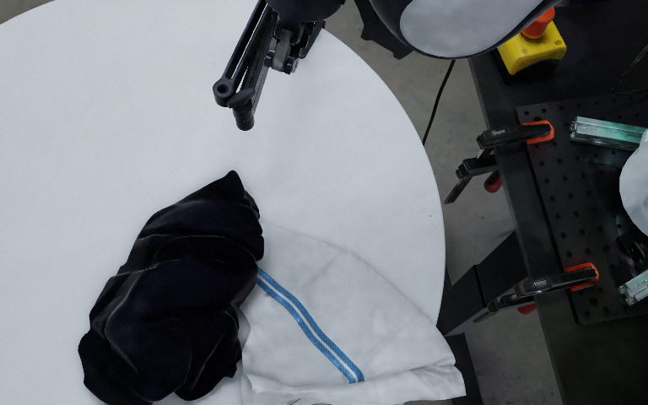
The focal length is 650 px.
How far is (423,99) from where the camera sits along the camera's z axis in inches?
73.19

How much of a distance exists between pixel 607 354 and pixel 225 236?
1.676 feet

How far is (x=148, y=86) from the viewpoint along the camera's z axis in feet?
3.438

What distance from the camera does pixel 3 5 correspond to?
1.915 metres

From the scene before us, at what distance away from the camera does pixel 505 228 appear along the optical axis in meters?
1.736

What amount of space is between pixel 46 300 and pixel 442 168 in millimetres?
1151

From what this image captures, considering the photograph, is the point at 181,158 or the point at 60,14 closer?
the point at 181,158

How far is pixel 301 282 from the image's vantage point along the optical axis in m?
0.924

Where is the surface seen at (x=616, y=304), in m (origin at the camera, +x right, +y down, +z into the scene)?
(0.363, 0.126, 0.802)

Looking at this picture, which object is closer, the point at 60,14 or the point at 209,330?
the point at 209,330

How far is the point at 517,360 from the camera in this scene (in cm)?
162.0

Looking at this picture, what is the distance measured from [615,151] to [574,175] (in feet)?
0.235

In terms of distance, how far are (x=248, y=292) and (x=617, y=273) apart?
0.491 meters

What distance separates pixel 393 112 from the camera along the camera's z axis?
41.42 inches

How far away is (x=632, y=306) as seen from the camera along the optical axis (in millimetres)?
802

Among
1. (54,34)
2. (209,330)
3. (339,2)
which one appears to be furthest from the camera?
(54,34)

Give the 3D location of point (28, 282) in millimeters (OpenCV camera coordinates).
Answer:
(-427, 115, 933)

